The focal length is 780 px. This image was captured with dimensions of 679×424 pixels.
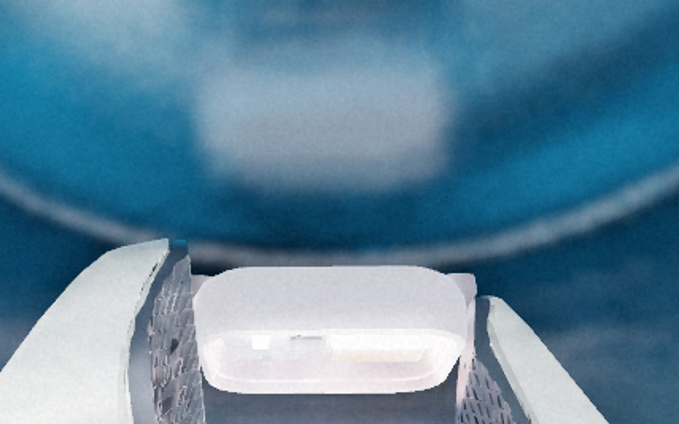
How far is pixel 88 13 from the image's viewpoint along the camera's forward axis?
0.113 meters

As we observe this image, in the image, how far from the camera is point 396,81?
0.128 meters

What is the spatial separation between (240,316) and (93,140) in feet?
0.147

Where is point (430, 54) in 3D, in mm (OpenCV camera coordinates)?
(14, -25, 123)

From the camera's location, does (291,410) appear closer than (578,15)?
No

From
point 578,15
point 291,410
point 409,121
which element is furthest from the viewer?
point 291,410

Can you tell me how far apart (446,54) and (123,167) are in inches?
2.52

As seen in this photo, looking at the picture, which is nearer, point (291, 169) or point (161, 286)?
point (161, 286)

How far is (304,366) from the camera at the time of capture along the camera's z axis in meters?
0.153

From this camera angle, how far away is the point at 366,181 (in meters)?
0.152

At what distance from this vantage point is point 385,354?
14.7 centimetres

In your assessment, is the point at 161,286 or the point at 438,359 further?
the point at 438,359

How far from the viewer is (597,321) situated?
0.155 m

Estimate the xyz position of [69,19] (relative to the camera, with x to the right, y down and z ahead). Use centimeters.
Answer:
(-4.0, -2.9, 11.3)

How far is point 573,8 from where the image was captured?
116 mm

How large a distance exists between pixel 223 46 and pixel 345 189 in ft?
0.148

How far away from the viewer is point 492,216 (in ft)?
0.540

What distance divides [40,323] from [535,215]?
0.349 ft

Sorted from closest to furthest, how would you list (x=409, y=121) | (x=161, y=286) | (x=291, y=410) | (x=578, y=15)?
(x=161, y=286) → (x=578, y=15) → (x=409, y=121) → (x=291, y=410)

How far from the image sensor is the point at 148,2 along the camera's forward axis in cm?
11.1

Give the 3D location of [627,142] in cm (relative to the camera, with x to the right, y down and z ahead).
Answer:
(5.2, -1.3, 14.4)
